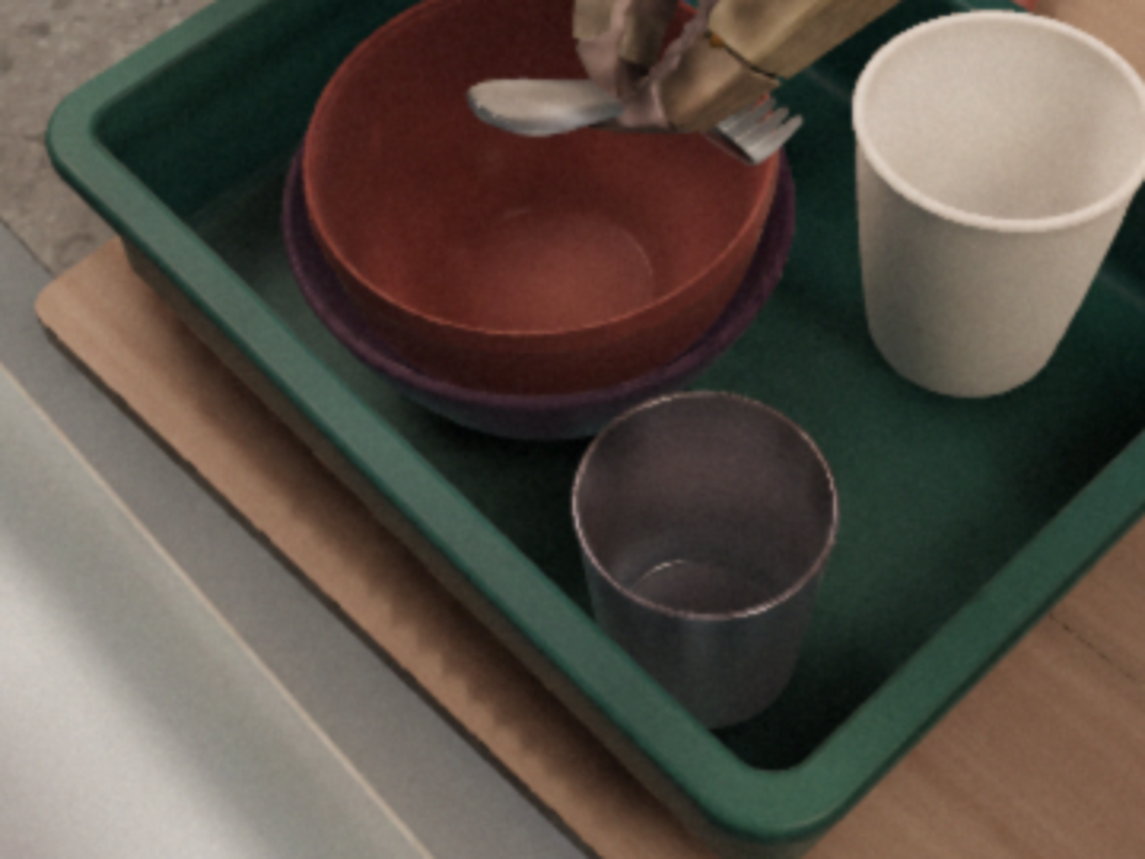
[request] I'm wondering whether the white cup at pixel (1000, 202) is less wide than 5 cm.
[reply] Nope
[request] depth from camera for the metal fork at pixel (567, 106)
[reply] Around 39.9 cm
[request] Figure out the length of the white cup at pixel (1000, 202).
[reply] Around 11.9 cm
